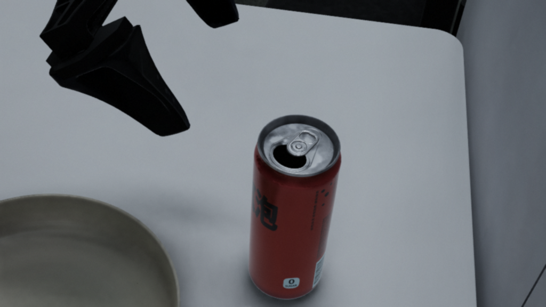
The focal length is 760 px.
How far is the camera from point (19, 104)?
2.329ft

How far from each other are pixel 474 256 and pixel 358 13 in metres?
0.76

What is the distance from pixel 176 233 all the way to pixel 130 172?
0.254 feet

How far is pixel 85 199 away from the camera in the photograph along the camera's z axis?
0.59 metres

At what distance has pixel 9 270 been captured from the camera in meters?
0.58

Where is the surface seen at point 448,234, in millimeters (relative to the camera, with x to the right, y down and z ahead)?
(146, 67, 634)

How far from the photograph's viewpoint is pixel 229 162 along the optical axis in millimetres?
675

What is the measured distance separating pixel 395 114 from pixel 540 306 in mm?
296

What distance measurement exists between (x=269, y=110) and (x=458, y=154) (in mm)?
180

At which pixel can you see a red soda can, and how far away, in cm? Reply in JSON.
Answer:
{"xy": [286, 162], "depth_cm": 54.4}

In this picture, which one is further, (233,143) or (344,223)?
(233,143)

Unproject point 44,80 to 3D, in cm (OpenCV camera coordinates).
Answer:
(-21.9, -7.0, 73.4)

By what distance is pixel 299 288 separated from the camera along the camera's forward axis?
1.859ft

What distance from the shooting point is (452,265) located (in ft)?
2.01

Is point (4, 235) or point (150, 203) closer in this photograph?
point (4, 235)

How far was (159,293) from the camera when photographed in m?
0.57

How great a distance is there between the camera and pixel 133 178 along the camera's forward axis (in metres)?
0.66

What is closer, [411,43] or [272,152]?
[272,152]
